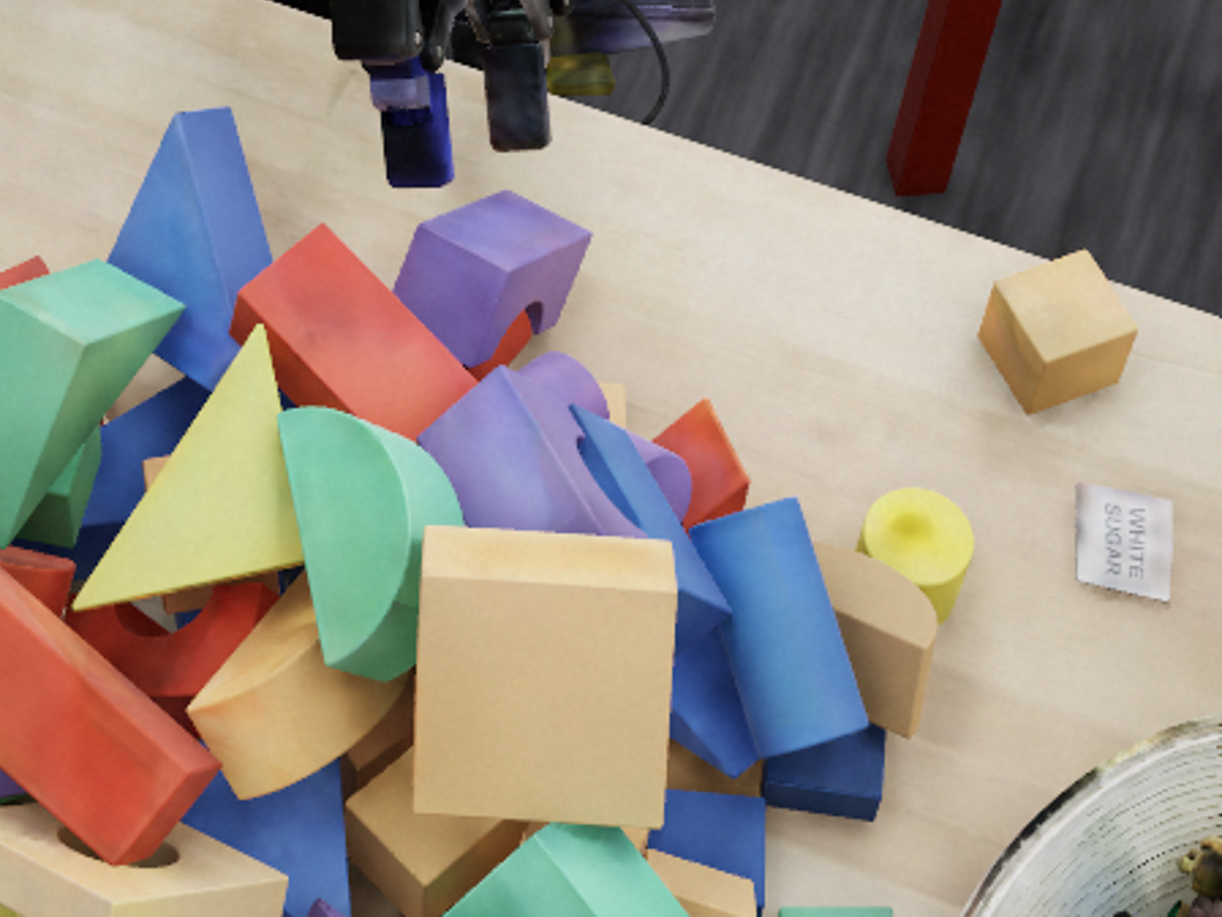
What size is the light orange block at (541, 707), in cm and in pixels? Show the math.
True size ≈ 8.3 cm
Opposite edges: (534, 821), (552, 533)
Apparent size = √((552 − 534)² + (821 − 533)²) = 289 px
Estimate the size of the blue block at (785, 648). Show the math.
True size ≈ 7.4 cm
Opposite edges: (742, 511), (815, 745)
Apparent size = √((815 − 742)² + (745 − 511)²) = 245 px
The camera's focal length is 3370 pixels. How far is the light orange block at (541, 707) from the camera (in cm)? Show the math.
Depth = focal length × true size ÷ apparent size = 3370 × 8.3 ÷ 289 = 96.8 cm
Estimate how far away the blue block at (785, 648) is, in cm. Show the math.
Depth = focal length × true size ÷ apparent size = 3370 × 7.4 ÷ 245 = 101.8 cm
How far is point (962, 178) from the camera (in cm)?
245.4
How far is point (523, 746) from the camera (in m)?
0.976
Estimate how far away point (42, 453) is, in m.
1.050
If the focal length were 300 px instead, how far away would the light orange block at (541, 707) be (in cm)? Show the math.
Depth = focal length × true size ÷ apparent size = 300 × 8.3 ÷ 289 = 8.6 cm
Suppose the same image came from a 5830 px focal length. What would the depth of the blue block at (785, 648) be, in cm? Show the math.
Depth = focal length × true size ÷ apparent size = 5830 × 7.4 ÷ 245 = 176.1 cm
